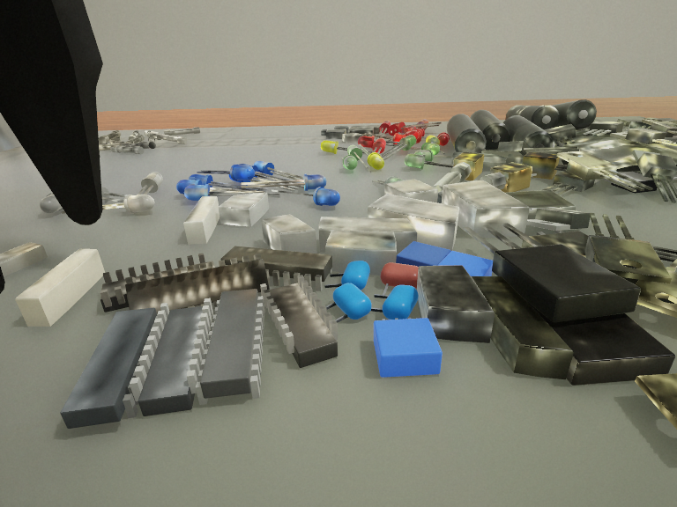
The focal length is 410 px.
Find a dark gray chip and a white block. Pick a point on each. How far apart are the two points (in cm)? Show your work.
Dark gray chip: pixel (185, 349), depth ≈ 7.0 cm
White block: pixel (73, 283), depth ≈ 9.0 cm
Offset across the image ≈ 3.3 cm
Depth offset = 9.0 - 7.0 = 2.0 cm
Total distance = √(offset across the image² + depth offset²) = √(3.3² + 2.0²) = 3.9 cm
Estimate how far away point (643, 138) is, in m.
0.162
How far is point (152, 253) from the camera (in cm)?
11.1
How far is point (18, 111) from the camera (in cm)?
8.7
